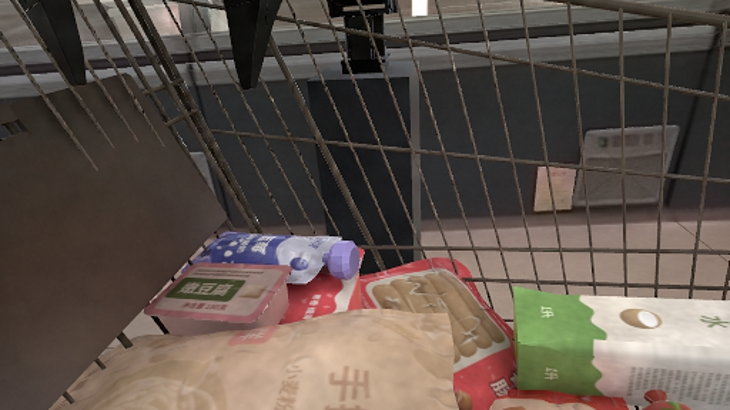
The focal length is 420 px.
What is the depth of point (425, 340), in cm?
24.0
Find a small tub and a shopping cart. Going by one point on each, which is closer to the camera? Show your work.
Small tub: pixel (247, 293), depth: about 28.6 cm
Shopping cart: pixel (146, 197), depth: about 31.8 cm
Comparison: 28.6 < 31.8
Closer to the camera: small tub
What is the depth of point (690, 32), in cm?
113.3
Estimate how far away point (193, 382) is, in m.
0.223
